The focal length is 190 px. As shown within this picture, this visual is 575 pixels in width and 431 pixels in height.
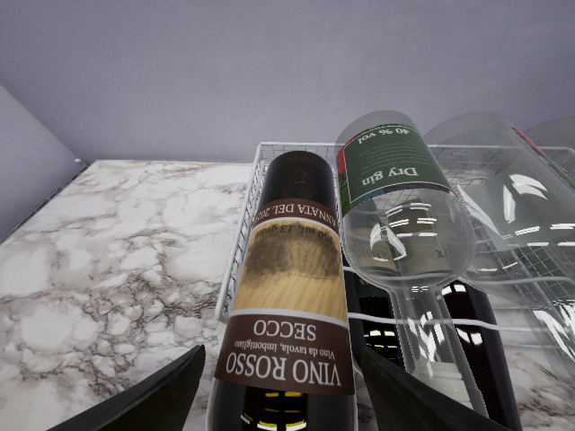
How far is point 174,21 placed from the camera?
0.276m

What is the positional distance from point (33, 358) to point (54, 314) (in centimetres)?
5.0

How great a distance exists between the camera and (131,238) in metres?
0.334

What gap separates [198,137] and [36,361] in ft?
1.367

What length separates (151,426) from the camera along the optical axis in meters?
0.063

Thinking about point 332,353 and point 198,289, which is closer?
point 332,353

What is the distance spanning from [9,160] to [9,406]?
433 millimetres

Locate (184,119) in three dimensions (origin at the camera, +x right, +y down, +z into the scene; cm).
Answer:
(-21.5, -20.0, 39.1)

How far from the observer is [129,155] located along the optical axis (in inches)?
18.36

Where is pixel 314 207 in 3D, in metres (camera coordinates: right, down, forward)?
(0.019, -0.005, 0.134)

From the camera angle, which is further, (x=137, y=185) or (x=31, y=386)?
(x=137, y=185)

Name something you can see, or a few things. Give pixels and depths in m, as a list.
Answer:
- white wire rack (221,296): 0.126 m
- clear bottle (389,200): 0.127 m
- dark wine bottle (288,264): 0.105 m

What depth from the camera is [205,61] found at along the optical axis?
312 millimetres

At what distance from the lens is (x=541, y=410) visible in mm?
195

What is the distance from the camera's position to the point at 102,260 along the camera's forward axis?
0.309 m

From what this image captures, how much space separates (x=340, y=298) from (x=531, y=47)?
1.547 ft

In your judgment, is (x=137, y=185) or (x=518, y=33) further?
(x=137, y=185)

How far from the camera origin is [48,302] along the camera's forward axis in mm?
271
